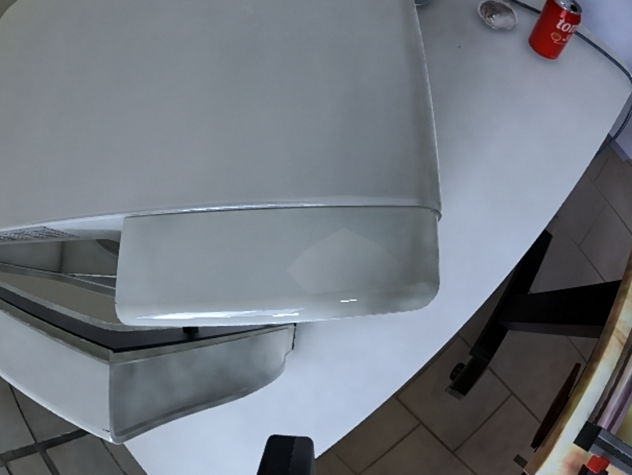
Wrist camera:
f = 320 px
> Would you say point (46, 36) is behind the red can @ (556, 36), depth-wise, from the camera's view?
Nope
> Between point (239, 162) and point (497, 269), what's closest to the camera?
Of the two, point (239, 162) and point (497, 269), the one nearest the camera is point (239, 162).
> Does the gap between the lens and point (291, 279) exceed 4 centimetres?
Yep
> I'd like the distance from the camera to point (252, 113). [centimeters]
In this image, the depth of point (252, 113) is roughly 9.5 centimetres.
